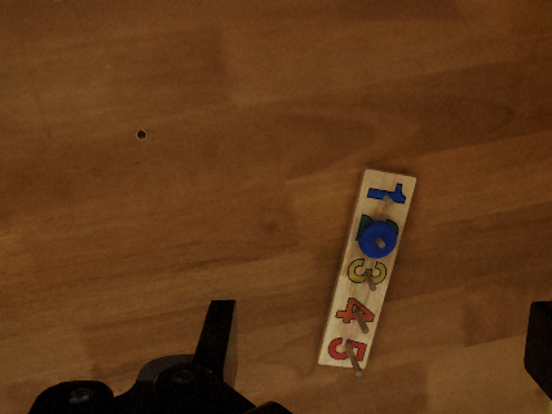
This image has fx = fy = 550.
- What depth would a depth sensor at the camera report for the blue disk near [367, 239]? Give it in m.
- About 0.535 meters.
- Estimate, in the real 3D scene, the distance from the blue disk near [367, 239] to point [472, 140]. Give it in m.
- I'd say 0.145 meters.
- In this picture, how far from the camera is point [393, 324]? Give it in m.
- Its depth is about 0.592 meters.
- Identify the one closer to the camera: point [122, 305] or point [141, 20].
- Point [141, 20] is nearer the lens.
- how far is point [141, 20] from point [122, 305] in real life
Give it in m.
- Estimated: 0.272 meters.
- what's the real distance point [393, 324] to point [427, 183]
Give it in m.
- Estimated: 0.159 meters.
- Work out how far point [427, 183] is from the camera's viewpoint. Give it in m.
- 0.549 meters from the camera.
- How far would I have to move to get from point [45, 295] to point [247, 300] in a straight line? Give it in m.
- My estimate is 0.196 meters.
